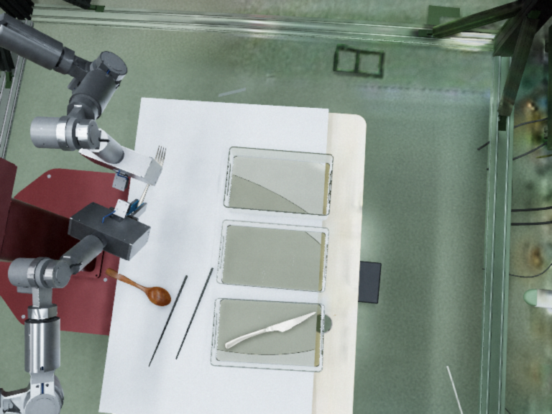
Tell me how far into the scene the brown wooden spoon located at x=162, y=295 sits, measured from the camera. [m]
1.26 meters

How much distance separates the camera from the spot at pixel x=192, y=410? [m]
1.20 meters

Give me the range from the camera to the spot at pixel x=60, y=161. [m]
2.01 meters

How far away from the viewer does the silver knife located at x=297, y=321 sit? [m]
1.23 meters

